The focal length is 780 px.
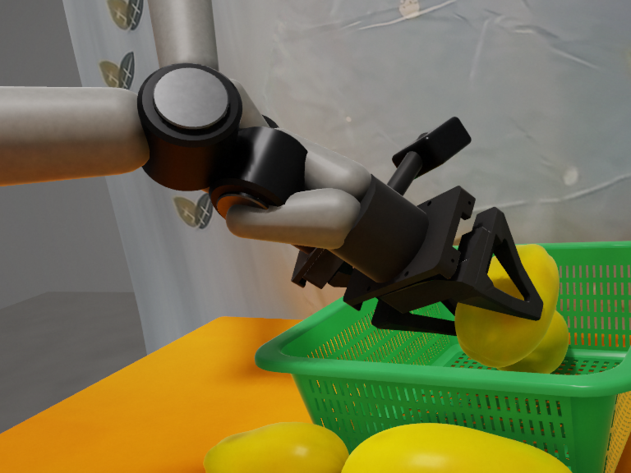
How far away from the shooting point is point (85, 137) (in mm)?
451

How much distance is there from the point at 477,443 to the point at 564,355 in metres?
0.265

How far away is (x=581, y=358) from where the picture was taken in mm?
735

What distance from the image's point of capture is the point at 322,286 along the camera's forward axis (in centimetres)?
73.2

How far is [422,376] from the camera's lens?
1.567 feet

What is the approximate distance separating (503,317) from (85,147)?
0.950ft

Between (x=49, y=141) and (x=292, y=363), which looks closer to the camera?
(x=49, y=141)

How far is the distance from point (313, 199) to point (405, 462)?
165 millimetres

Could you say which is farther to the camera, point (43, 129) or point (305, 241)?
point (305, 241)

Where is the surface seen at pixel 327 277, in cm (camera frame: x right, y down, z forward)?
(1.1, 3.8, 72.7)

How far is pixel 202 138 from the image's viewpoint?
459mm

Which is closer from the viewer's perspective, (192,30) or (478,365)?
(192,30)

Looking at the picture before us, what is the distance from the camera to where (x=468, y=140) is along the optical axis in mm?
563

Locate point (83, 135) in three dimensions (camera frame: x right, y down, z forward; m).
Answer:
(-0.136, -0.059, 0.450)

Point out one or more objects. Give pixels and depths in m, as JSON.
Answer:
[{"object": "green plastic basket", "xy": [601, 438], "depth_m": 0.465}]

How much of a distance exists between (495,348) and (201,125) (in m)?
0.245

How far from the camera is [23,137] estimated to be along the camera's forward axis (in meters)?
0.440

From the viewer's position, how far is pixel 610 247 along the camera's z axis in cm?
72.6
